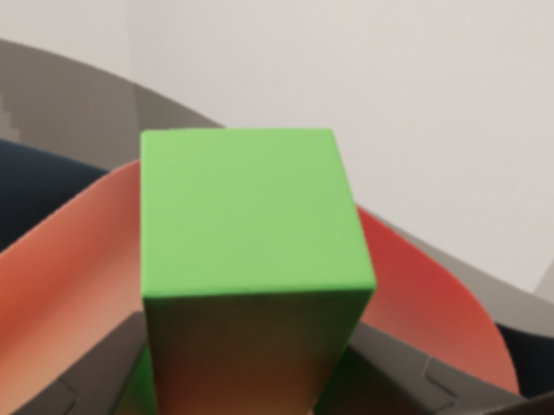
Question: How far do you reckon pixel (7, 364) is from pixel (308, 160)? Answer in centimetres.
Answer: Approximately 11 centimetres

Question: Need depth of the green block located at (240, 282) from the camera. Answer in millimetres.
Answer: Approximately 66 millimetres

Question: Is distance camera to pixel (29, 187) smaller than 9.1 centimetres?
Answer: No

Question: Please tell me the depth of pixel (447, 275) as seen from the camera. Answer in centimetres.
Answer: Approximately 15 centimetres

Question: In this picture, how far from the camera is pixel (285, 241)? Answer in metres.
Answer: Approximately 0.07 metres

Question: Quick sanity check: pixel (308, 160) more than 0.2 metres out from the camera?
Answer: No

